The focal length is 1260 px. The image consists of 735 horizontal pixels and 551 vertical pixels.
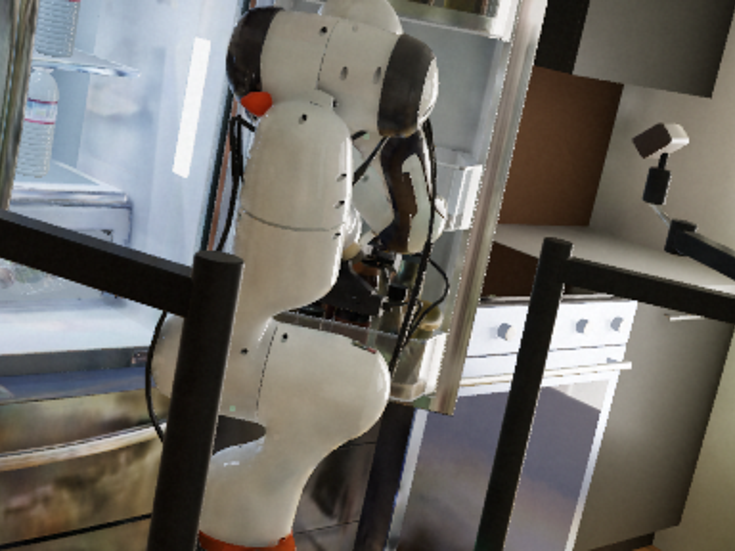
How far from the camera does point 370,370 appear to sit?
1302mm

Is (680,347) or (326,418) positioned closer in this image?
(326,418)

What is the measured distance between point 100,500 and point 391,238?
2.334 ft

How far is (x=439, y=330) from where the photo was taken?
78.54 inches

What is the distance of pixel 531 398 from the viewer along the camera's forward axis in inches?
55.59

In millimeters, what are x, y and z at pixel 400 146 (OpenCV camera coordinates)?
(39, -150, 1457)

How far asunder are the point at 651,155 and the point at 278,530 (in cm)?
65.8

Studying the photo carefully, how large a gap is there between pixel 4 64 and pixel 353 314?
62.6 centimetres

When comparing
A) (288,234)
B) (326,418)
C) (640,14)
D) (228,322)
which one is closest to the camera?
(228,322)

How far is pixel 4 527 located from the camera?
6.120 feet

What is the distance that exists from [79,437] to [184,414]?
1.131 m

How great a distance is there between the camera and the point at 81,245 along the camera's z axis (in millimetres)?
860

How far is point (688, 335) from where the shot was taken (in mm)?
3641

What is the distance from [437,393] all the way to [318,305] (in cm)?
24.2

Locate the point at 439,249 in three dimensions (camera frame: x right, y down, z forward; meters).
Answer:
(0.119, -0.043, 2.086)

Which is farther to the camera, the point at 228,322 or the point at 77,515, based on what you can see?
the point at 77,515

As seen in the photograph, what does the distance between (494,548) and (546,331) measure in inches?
10.38

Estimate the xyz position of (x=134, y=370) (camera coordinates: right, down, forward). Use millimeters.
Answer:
(-379, 155, 2051)

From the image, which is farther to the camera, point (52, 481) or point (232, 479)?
point (52, 481)

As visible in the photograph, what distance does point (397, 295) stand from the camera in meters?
1.914

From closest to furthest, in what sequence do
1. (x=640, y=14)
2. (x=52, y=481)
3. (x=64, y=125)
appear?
(x=52, y=481)
(x=64, y=125)
(x=640, y=14)

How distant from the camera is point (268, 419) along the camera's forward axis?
130.9cm

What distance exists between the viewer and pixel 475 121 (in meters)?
2.028
